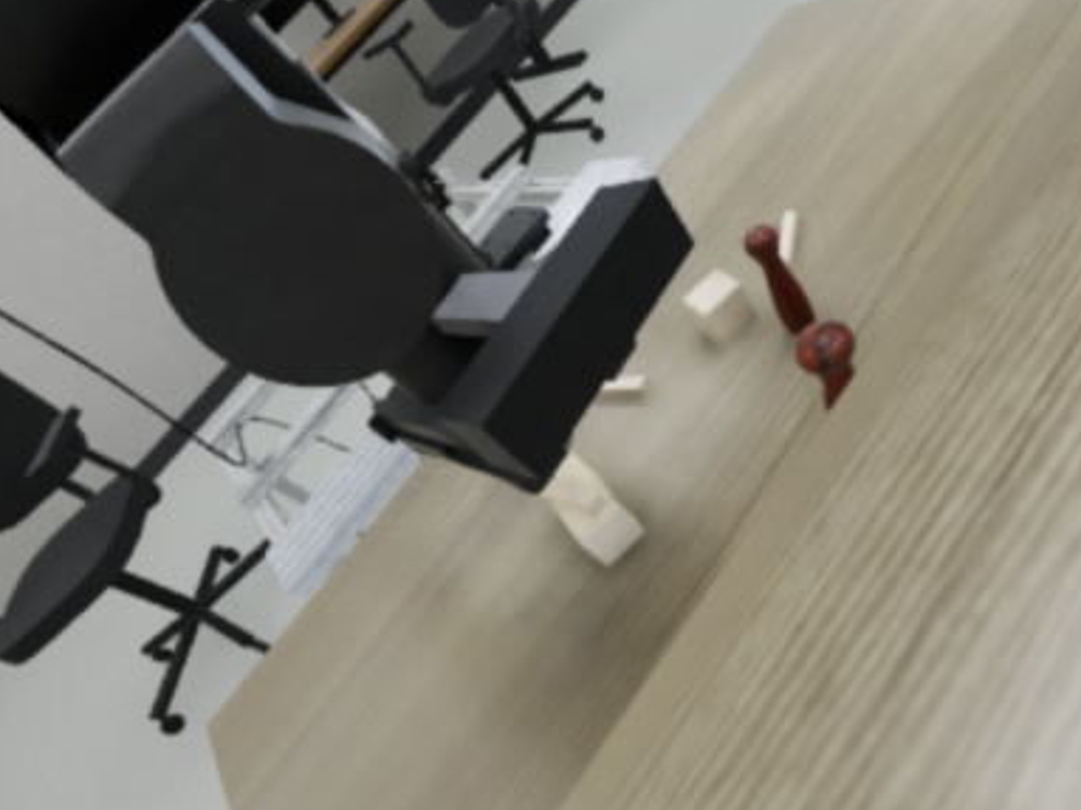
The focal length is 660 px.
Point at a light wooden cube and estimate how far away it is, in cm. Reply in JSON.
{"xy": [718, 292], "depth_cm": 39.8}
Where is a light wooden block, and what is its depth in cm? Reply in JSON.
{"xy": [613, 529], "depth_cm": 35.3}
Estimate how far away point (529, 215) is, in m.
0.633
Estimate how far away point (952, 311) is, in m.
0.174
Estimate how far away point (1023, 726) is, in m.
0.118
